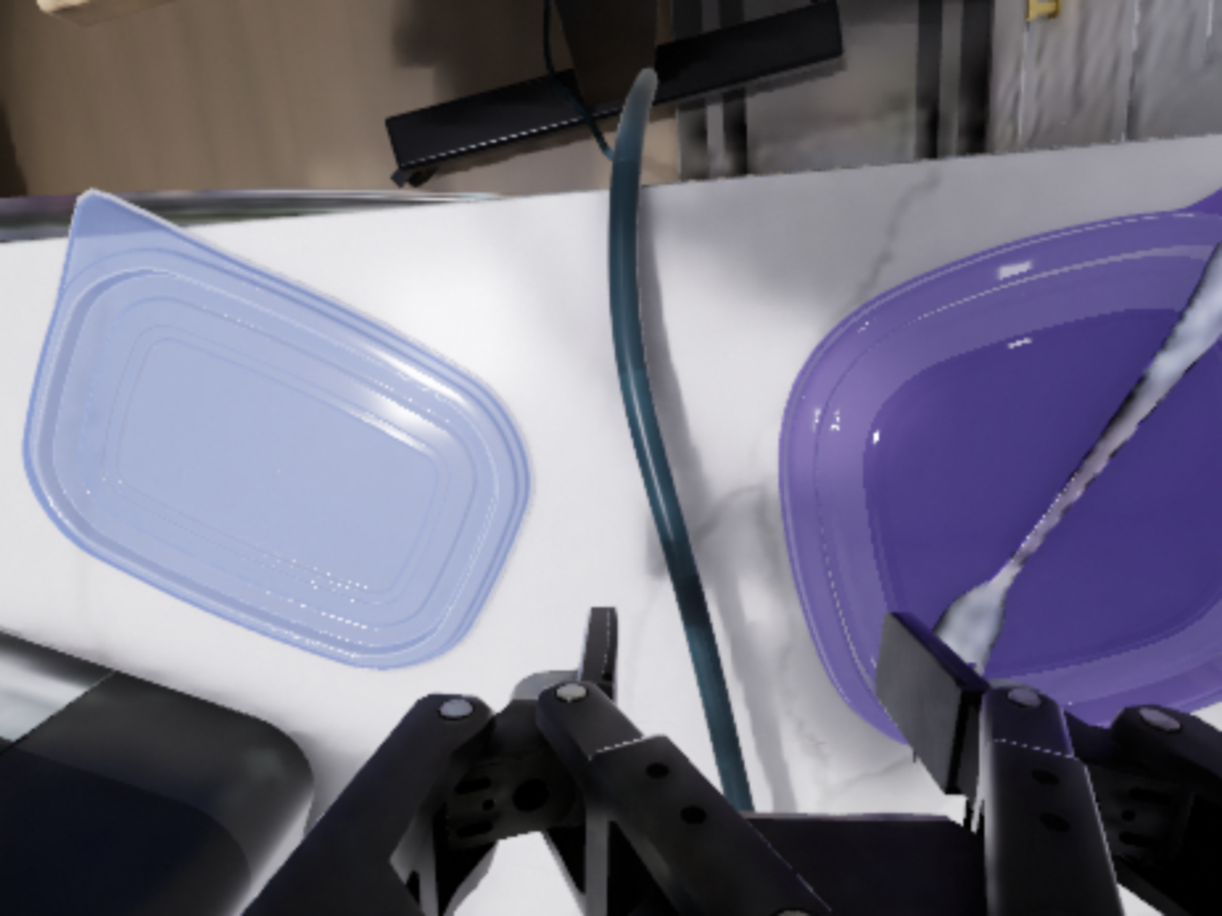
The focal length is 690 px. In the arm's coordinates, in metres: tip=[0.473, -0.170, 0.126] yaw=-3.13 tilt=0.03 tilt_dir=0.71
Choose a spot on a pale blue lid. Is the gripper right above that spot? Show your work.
Pale blue lid: pixel (143, 439)
Going straight down, the gripper lands at: (712, 539)
Gap right in the picture ≈ -0.189 m
Gap up in the picture ≈ 0.031 m
Picture right, in the arm's axes = (cos(yaw), sin(yaw)) = (cos(-3.13), sin(-3.13)) = (-1.000, -0.012)
Picture up, in the arm's axes = (-sin(yaw), cos(yaw)) = (0.012, -1.000)
Move = gap right × picture right + gap up × picture up = -0.189 × (-1.000, -0.012) + 0.031 × (0.012, -1.000) = (0.189, -0.029) m
Target = tip + move = (0.473, -0.170) + (0.189, -0.029) = (0.662, -0.199) m
Length of the move = √(0.189² + (-0.029)²) = 0.191 m
Lined up (within 0.02 m)? 0.191 ≥ 0.02, so no
